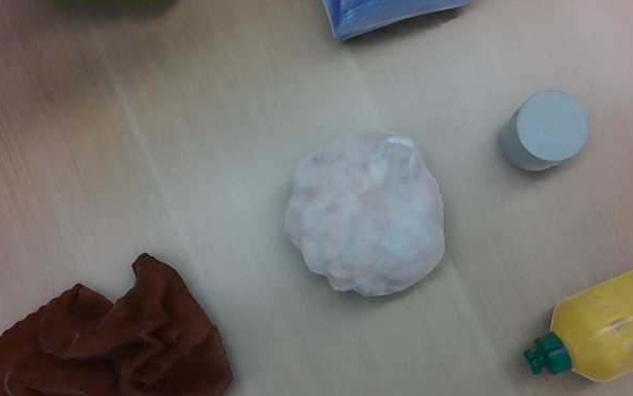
Of the bath puff located at 347,219 and the jar located at 513,156, the one in front from the camera's view is the bath puff.
Pixel 62,329 sits 44 centimetres from the camera.
The camera depth at the brown cloth located at 74,370 is 43 centimetres.
The estimated depth of pixel 311,388 from the camera is 44 centimetres.
Pixel 132,11 has a depth from the camera of 49 centimetres.
The distance from the brown cloth located at 74,370 to pixel 392,297 is 25 centimetres.
